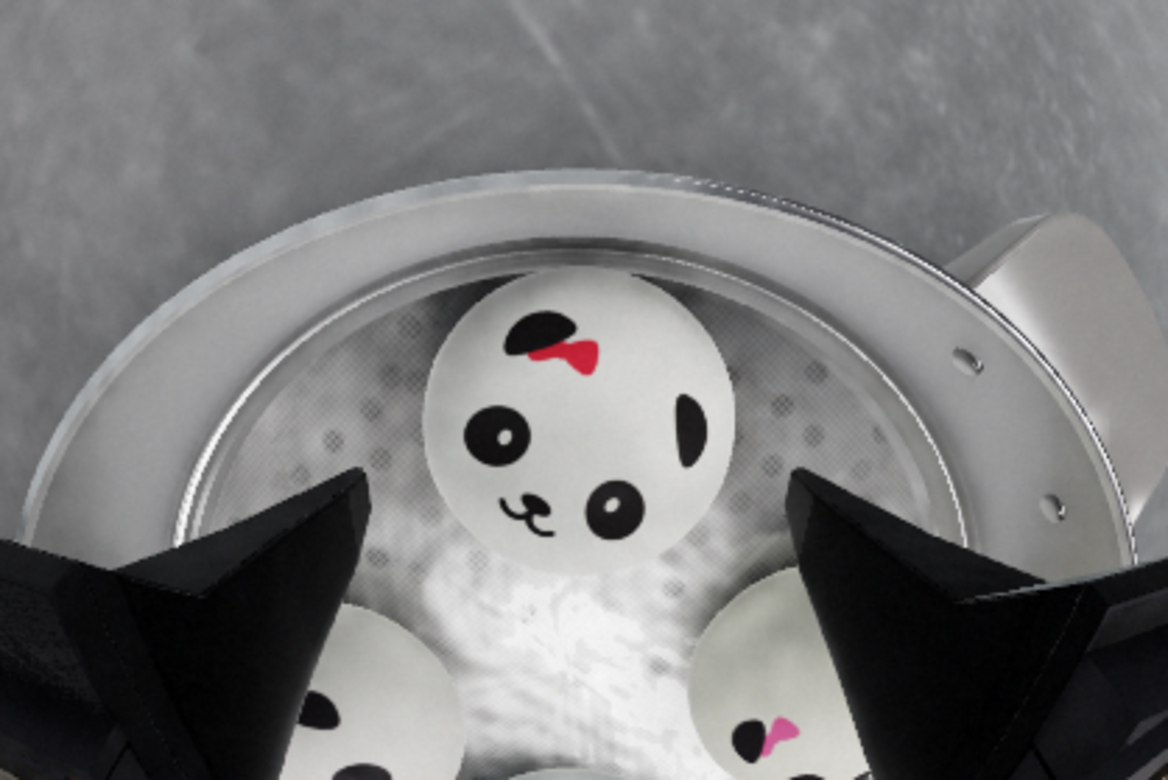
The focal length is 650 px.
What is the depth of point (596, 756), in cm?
16.0
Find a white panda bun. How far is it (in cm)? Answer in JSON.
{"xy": [613, 409], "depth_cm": 11.5}
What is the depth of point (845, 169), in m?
0.17
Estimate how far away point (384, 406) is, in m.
0.16
